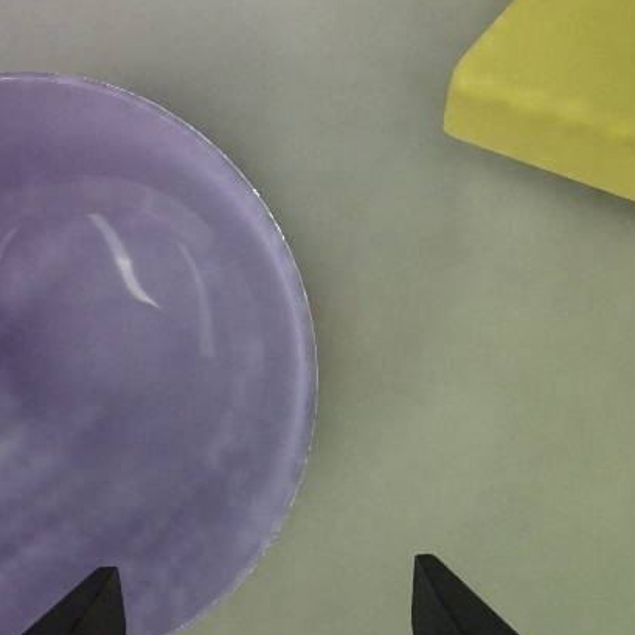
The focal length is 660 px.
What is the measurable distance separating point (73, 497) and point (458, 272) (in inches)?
5.12

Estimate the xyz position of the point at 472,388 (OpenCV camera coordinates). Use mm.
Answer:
(45, 21, 192)

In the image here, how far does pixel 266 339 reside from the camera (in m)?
0.18

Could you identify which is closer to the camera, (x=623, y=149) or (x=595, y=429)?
(x=623, y=149)

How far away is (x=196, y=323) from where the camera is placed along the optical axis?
19.5 centimetres

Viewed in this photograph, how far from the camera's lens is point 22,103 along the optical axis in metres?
0.15

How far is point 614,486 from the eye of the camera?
7.42 inches

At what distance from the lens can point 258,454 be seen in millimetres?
177

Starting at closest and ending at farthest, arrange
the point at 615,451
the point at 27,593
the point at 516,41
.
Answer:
the point at 516,41
the point at 27,593
the point at 615,451

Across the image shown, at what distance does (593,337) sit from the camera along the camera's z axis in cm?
18.7

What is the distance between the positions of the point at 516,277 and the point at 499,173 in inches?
1.20

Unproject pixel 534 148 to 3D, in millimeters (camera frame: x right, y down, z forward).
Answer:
(50, -39, 150)

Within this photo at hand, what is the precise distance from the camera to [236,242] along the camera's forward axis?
0.583 feet

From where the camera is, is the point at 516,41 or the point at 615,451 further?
the point at 615,451

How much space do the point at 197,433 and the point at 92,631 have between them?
0.346ft

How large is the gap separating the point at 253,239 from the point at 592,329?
0.327ft

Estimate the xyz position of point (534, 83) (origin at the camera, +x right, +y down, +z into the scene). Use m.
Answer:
(0.041, -0.045, 0.124)

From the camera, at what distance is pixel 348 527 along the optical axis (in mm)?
199

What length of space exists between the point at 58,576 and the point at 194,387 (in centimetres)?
6.1

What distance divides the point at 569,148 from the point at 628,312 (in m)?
0.07

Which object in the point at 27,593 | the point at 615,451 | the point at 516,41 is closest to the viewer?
the point at 516,41

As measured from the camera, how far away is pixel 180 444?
19.4cm

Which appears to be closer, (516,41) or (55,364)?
(516,41)
